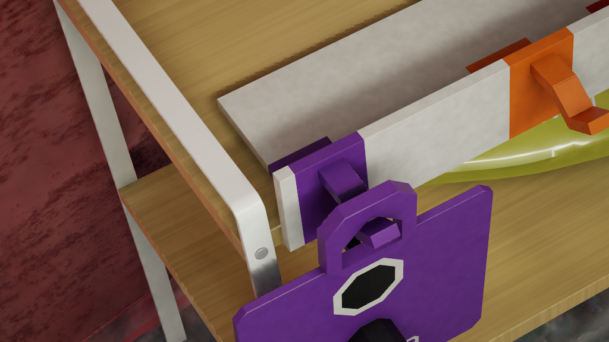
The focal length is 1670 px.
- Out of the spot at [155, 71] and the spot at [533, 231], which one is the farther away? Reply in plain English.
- I think the spot at [533, 231].
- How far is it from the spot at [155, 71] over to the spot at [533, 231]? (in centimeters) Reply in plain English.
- They're about 26.1 cm apart.
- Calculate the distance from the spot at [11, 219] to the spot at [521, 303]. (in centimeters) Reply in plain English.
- 30.0 cm or so.
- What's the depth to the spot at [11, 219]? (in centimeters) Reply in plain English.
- About 95.7 cm from the camera.
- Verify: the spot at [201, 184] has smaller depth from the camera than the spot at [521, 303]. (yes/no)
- Yes
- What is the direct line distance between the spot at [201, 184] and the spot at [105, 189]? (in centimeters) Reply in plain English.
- My estimate is 30.7 cm.
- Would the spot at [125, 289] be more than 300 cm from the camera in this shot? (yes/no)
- No
